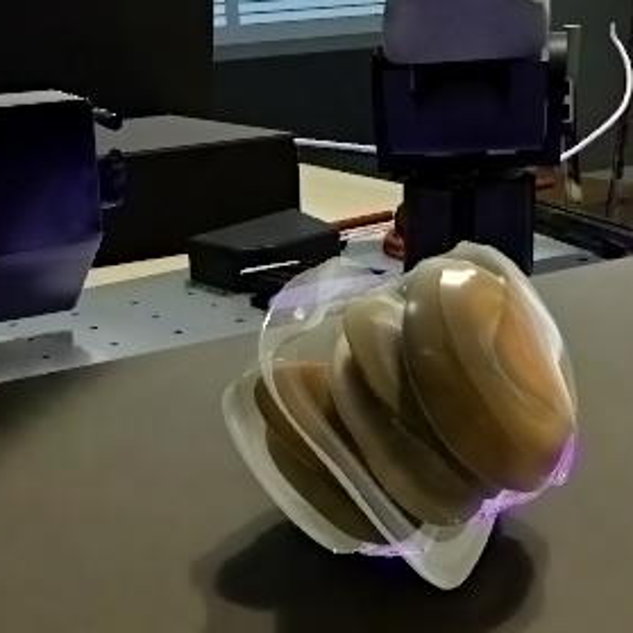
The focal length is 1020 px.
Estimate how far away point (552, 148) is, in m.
0.455
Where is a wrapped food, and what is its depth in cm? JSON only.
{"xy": [368, 429], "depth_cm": 10.4}
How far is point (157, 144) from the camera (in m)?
0.842
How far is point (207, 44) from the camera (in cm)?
109.2
